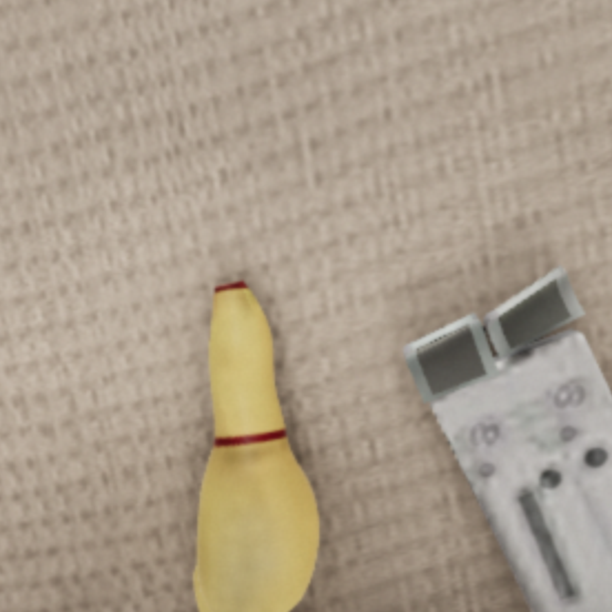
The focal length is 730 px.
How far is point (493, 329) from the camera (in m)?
0.229
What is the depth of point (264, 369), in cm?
23.3
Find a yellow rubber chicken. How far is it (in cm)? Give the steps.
Location: (249, 444)
Edge pixels: (199, 496), (316, 504)
Span in pixels = √((316 - 199)² + (504 - 496)²) = 117 px
Real span ≈ 3.7 cm
Distance from the camera = focal length × real span / span in pixels = 730 × 3.7 / 117 = 23.1 cm
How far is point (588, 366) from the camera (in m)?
0.230
